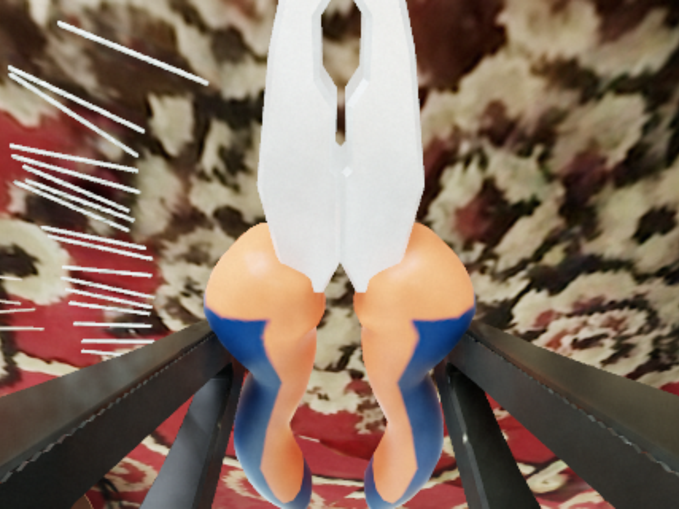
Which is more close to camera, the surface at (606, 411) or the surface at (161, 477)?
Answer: the surface at (606, 411)
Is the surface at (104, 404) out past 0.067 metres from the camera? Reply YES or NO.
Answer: NO
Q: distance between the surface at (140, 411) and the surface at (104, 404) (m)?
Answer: 0.007 metres
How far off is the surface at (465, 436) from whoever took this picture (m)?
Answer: 0.071 metres
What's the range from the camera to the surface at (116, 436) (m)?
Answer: 0.039 metres
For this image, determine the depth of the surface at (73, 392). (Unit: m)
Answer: 0.040 metres
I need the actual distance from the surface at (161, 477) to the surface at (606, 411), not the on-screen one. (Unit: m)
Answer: 0.070 metres
